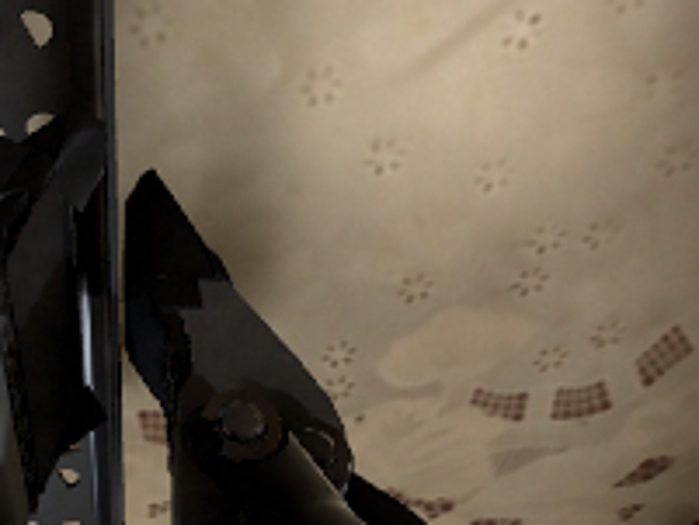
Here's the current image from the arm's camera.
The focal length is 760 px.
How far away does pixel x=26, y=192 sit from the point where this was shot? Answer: 8.2 cm
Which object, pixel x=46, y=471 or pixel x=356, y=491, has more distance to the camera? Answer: Pixel x=46, y=471
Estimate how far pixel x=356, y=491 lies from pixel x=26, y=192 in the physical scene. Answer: 5.3 cm
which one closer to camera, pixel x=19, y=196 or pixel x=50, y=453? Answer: Pixel x=19, y=196
